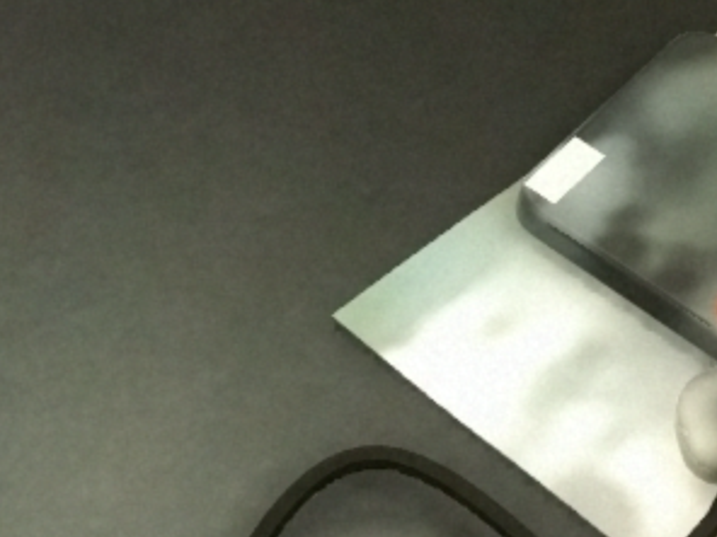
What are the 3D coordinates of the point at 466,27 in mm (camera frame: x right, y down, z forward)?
(29, -65, 1159)

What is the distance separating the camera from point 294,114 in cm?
114.1

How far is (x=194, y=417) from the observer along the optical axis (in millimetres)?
1075

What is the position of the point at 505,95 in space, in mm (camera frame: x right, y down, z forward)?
(39, -46, 1141)

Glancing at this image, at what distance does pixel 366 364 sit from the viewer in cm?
108.3

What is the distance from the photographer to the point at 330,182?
1.124 m

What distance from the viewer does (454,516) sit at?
3.446 feet

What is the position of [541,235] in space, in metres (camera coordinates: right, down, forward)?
(0.047, -0.008, 1.100)

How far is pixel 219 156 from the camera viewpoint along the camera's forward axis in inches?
44.59

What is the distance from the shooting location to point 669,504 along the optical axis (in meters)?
1.047

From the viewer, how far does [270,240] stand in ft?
3.649

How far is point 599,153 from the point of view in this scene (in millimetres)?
1108
